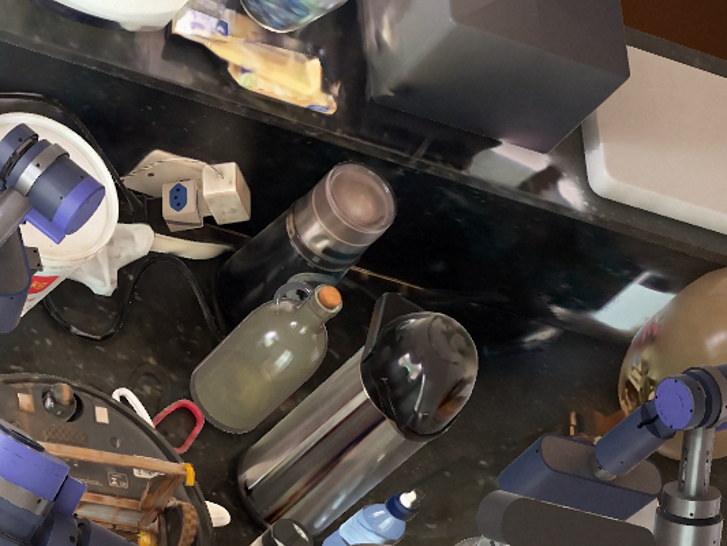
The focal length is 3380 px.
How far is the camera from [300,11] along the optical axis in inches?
149.28

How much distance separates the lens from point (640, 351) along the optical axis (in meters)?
4.108

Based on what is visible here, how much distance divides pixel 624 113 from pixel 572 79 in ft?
0.662

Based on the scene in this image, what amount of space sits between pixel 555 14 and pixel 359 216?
33.6 cm

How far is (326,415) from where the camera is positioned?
11.996 feet

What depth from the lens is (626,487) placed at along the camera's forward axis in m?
3.591

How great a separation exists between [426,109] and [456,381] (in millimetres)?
447

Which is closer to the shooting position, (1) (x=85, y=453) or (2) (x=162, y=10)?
(1) (x=85, y=453)

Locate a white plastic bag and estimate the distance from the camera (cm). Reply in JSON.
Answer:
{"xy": [108, 264], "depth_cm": 376.5}

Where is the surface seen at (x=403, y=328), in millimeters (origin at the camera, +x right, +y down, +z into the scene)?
(42, 59, 3586)

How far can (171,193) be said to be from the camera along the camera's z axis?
12.679 feet

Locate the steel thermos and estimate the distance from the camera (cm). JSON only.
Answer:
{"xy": [296, 471], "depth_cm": 370.9}

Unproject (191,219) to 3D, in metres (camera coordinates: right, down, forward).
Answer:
(-0.196, -0.062, 3.860)

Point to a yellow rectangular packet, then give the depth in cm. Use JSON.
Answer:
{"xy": [265, 73], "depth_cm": 379.1}

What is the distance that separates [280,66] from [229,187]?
148 mm

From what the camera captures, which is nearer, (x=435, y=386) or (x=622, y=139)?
(x=435, y=386)

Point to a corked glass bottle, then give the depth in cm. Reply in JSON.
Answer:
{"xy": [292, 325], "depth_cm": 371.6}

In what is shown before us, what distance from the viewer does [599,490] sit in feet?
11.765

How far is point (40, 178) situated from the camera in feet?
10.481

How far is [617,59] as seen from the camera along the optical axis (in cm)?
388.5

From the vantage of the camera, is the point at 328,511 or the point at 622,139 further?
the point at 622,139

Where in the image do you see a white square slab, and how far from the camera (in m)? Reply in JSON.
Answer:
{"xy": [726, 145], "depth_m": 4.129}
